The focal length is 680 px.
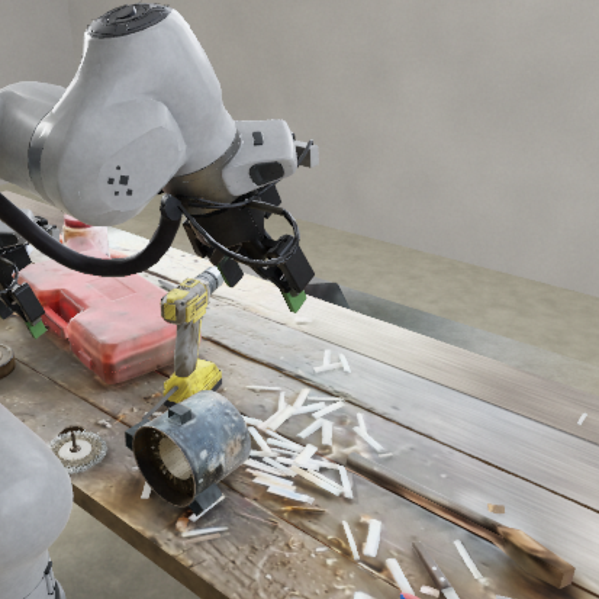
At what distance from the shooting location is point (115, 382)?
1.26 meters

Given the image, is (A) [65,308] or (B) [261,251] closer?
(B) [261,251]

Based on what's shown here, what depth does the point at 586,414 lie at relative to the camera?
4.076 ft

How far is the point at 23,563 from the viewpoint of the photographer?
52.6cm

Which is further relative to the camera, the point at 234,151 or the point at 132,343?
the point at 132,343

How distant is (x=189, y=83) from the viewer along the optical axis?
21.12 inches

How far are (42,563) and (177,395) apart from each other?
582mm

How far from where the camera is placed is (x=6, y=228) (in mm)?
945

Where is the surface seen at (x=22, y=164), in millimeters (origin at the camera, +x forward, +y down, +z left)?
(536, -109, 224)

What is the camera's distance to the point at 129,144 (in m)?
0.51

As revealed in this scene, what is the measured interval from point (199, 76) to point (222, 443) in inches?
23.14

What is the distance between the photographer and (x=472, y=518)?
96.2 cm

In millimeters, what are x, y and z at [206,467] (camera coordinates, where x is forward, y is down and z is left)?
(956, 240, 133)

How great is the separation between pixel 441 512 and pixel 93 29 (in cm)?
78.7

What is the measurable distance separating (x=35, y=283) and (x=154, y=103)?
3.515 feet

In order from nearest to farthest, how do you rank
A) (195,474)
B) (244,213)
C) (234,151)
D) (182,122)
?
(182,122)
(234,151)
(244,213)
(195,474)

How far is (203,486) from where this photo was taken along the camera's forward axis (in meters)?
0.96
